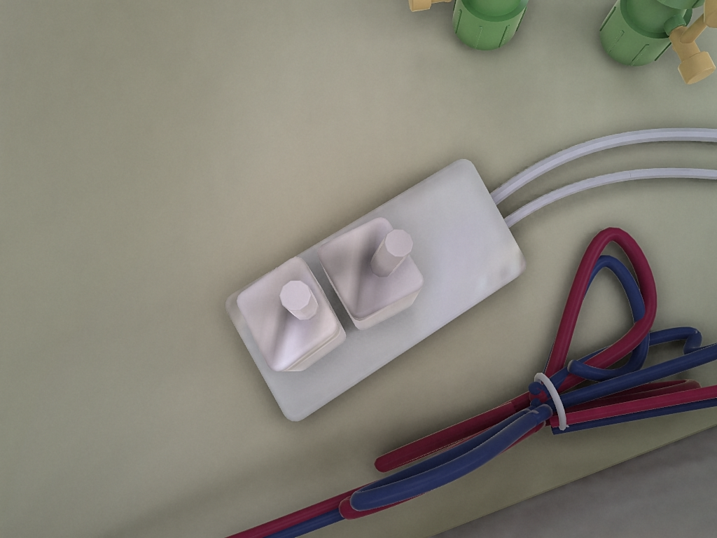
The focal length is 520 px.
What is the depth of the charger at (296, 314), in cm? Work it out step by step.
True size ≈ 2.3 cm
Edges: (253, 337), (327, 298)
Size in the image = √((327 − 253)² + (337 − 298)²) = 84 px
Distance from the camera = focal length × true size ÷ size in the image = 520 × 2.3 ÷ 84 = 14.2 cm
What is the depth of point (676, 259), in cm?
21.9
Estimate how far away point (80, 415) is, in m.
0.214
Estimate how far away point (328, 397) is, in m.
0.193
